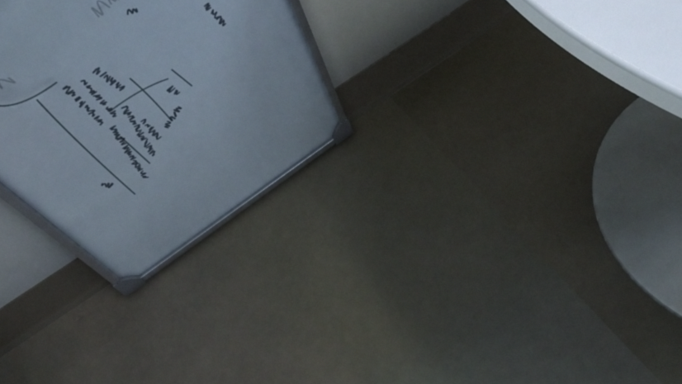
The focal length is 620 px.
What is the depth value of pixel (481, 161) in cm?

120.1

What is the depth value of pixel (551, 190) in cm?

112.3

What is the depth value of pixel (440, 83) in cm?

133.4

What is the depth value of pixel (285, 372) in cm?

109.9

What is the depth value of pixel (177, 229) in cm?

125.6

